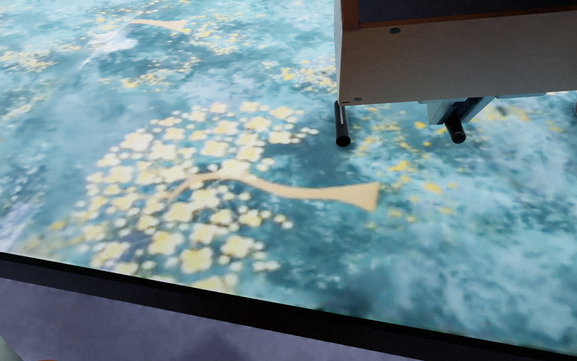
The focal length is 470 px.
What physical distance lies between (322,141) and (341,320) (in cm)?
16.5

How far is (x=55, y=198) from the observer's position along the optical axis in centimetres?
37.8

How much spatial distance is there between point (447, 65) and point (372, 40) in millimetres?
46

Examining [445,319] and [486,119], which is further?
[486,119]

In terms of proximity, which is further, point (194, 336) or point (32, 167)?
point (194, 336)

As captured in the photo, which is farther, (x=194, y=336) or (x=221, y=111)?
(x=194, y=336)

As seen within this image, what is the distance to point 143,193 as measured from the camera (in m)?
0.376

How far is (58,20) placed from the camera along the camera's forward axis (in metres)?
0.632

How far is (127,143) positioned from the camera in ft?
1.392

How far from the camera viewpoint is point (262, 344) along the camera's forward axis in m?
1.156

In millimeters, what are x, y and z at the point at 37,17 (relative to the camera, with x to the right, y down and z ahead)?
(-349, -226, 645)

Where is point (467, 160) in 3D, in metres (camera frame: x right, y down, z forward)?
(0.141, -0.016, 0.381)

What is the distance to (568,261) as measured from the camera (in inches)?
12.07

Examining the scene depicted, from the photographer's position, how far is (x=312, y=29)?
563 millimetres

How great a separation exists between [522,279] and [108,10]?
0.600m

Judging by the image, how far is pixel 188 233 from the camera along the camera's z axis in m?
0.343

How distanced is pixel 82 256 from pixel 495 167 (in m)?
0.315
